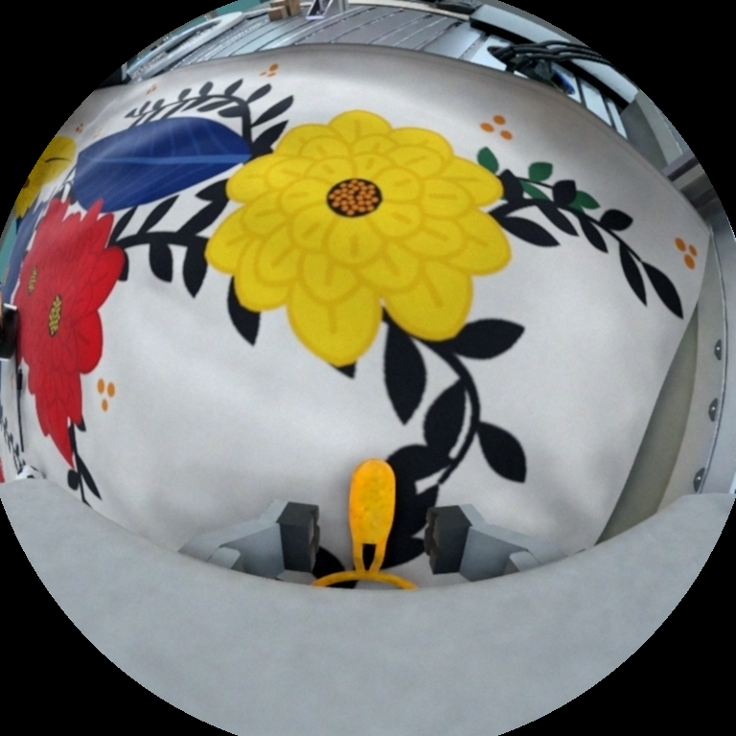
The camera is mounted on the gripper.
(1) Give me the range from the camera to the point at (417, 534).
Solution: ~95mm
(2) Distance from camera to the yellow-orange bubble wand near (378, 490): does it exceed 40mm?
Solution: yes
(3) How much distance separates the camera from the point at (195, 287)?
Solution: ~100mm
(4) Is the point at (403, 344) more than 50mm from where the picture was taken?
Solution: yes
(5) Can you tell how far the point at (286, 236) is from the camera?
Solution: ~98mm
